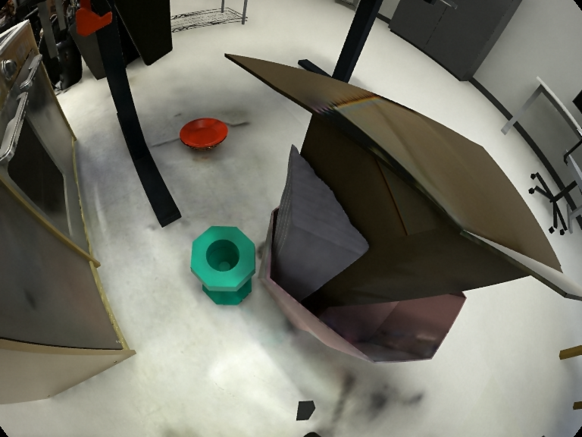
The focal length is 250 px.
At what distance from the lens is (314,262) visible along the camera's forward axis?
0.35 metres

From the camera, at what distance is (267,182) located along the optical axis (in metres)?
0.81

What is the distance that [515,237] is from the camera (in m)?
0.17

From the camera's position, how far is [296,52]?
53.51 inches

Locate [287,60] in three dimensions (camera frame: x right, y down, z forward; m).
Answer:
(-0.021, -0.952, 1.274)

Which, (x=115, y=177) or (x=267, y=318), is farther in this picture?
(x=115, y=177)

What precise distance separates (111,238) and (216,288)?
1.456 feet

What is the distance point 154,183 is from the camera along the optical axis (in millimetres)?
673

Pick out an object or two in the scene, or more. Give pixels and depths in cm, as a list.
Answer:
- packing carton (484, 231): 15.8 cm
- dark grey sheet (312, 215): 28.5 cm
- red plate (195, 129): 83.3 cm
- green stand (215, 260): 49.8 cm

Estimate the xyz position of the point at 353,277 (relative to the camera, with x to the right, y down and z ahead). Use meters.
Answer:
(0.094, 0.088, 0.354)

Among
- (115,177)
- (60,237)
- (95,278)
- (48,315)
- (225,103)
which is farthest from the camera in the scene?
(225,103)

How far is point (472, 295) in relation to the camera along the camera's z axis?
75.9cm

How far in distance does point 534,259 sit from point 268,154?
2.703 feet

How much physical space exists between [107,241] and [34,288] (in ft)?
1.33

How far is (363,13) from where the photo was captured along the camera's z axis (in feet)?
2.56

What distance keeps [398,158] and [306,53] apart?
1.60 meters

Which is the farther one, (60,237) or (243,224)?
(243,224)

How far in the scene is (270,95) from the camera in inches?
41.39
